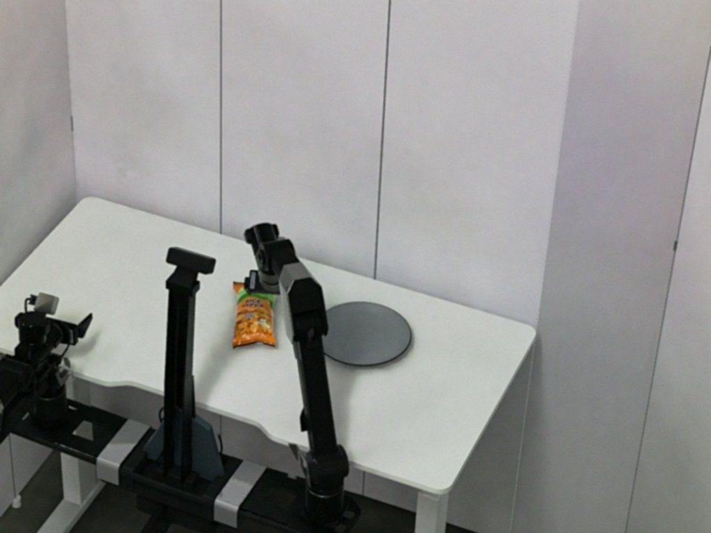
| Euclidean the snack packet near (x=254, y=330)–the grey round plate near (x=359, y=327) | 0.25 m. |
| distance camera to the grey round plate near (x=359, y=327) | 4.47 m. |
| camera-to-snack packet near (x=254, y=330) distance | 4.39 m. |
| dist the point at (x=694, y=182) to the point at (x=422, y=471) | 0.87 m. |
